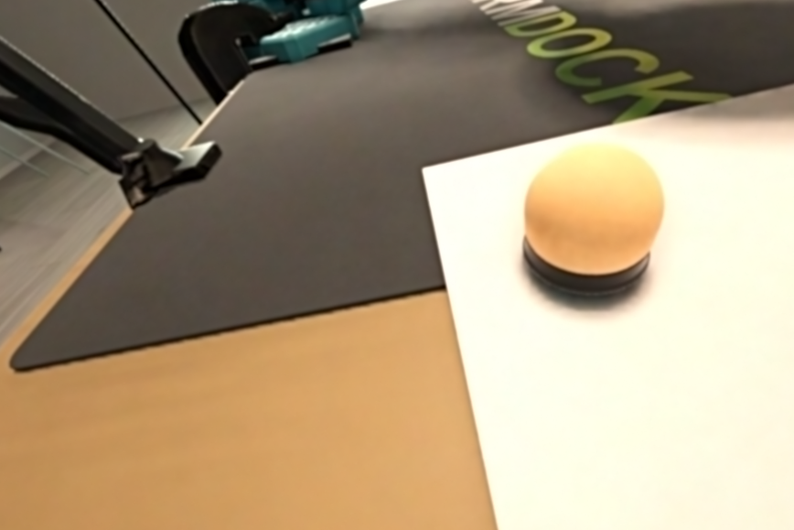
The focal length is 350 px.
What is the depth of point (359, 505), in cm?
5.6
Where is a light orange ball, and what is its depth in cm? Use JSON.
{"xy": [590, 224], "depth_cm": 6.0}
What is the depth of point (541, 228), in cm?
6.6
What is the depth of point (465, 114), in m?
0.14
